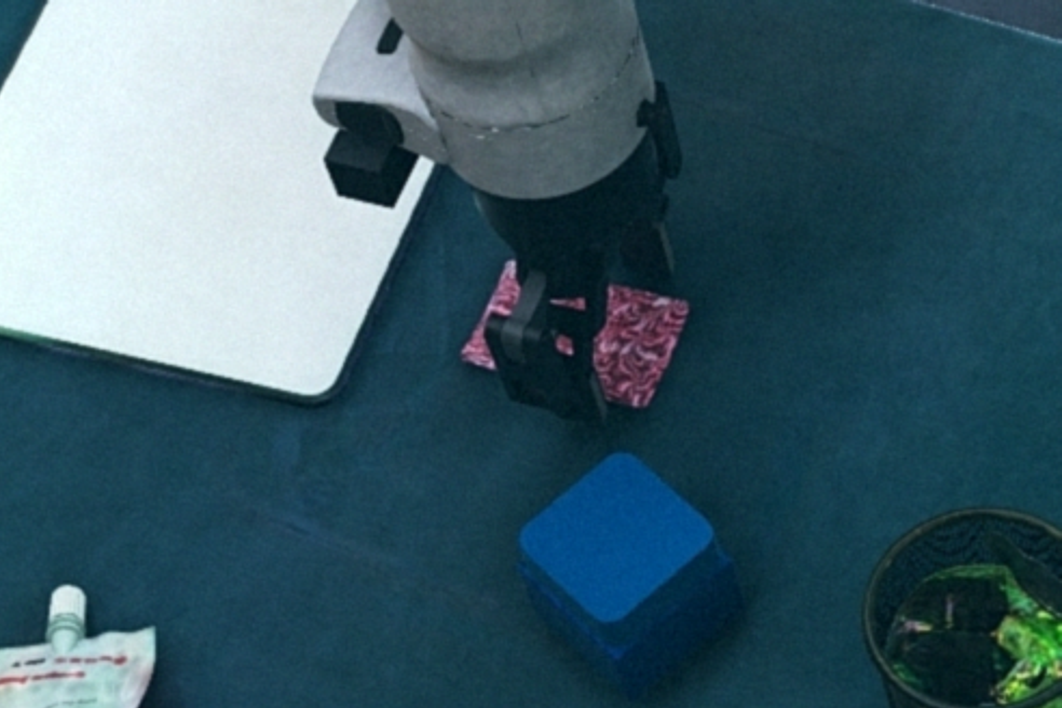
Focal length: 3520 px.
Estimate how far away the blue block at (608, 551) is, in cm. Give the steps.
Actual span ≈ 8.2 cm
Edge pixels: (561, 496), (692, 649)
Span in the image = √((692 - 561)² + (649 - 496)²) = 201 px
Depth = focal length · actual span / span in the image = 3520 · 8.2 / 201 = 143.6 cm
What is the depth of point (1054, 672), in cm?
129.2
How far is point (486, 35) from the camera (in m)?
1.266
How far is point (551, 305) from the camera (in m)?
1.449
